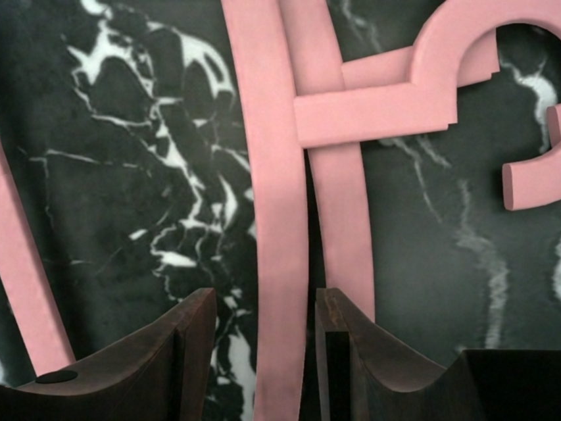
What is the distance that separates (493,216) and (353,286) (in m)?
0.06

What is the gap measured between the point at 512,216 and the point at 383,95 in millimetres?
66

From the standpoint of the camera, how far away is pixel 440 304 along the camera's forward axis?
0.16 metres

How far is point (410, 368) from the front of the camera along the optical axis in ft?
0.26

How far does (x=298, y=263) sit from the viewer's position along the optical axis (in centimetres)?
14.1

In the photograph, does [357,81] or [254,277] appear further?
[254,277]

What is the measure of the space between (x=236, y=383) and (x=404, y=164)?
101 mm

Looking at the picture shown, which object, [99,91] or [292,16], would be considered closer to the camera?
[292,16]

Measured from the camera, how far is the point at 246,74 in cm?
13.3

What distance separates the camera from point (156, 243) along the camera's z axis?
16.5 cm

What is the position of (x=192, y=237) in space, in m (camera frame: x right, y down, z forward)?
(-0.032, 0.010, 0.164)

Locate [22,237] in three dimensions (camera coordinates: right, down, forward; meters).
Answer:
(-0.081, 0.009, 0.143)

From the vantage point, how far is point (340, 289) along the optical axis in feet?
0.49

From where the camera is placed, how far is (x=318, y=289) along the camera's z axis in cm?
14.4

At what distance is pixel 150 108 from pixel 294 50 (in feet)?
0.19

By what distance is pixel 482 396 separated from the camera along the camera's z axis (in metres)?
0.03
